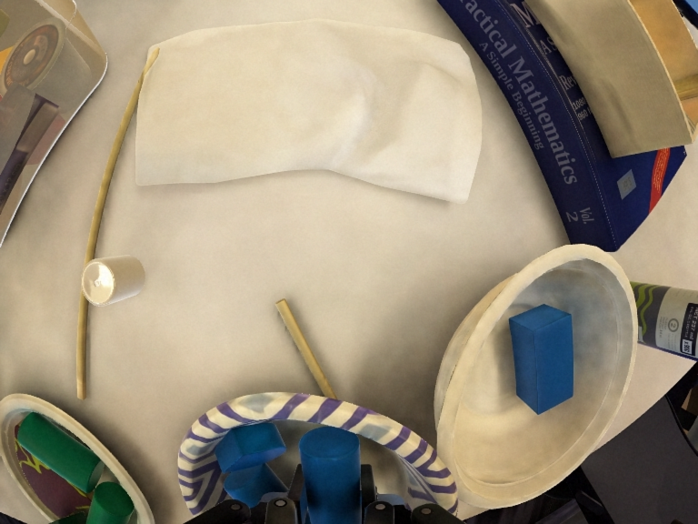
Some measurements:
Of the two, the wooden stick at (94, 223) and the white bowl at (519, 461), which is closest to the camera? The wooden stick
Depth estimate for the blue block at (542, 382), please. Roughly 0.159 m
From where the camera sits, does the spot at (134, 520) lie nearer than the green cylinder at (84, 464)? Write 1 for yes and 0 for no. 0
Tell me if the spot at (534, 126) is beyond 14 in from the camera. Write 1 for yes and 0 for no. 0
